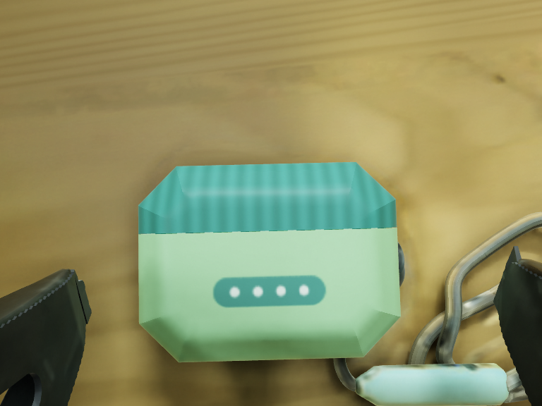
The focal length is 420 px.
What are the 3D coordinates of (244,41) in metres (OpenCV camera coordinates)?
(-0.007, -0.045, 0.116)

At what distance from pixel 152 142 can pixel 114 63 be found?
25mm

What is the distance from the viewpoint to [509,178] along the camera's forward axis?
114mm

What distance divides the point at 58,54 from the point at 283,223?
8.0 cm

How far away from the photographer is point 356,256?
91 millimetres

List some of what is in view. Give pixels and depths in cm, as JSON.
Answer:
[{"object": "grey lanyard cord", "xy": [468, 308], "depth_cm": 10.9}]

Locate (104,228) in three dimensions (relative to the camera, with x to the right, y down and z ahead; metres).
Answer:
(-0.045, 0.007, 0.114)

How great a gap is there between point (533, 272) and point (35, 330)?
0.272ft

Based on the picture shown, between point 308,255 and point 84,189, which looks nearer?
point 308,255

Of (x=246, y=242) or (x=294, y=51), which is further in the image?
(x=294, y=51)

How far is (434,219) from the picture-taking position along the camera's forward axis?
0.373 feet

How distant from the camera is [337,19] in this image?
0.382 ft

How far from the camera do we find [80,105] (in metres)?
0.115

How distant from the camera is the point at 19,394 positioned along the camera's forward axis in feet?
0.225

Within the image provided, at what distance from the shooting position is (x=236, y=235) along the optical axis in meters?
0.091

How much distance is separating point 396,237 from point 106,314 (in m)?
0.078

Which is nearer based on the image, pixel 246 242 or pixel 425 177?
pixel 246 242

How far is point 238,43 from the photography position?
4.57 inches
